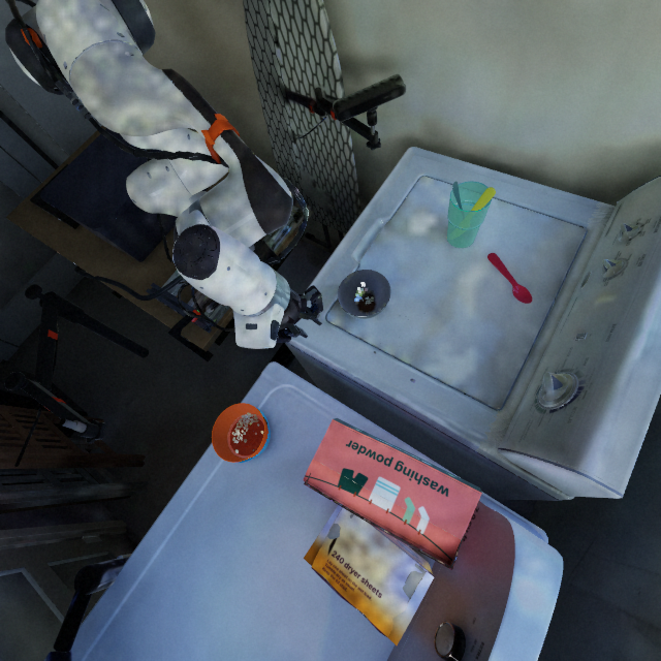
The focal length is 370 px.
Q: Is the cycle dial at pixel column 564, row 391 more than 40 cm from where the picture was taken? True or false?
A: true
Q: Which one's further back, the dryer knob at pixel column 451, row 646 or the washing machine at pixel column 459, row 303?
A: the washing machine
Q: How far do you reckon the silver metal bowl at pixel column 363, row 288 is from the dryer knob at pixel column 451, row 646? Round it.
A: 67 cm
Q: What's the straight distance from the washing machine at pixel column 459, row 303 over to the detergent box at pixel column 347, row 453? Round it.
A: 48 cm
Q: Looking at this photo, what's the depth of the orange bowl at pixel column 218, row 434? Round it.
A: 78 cm
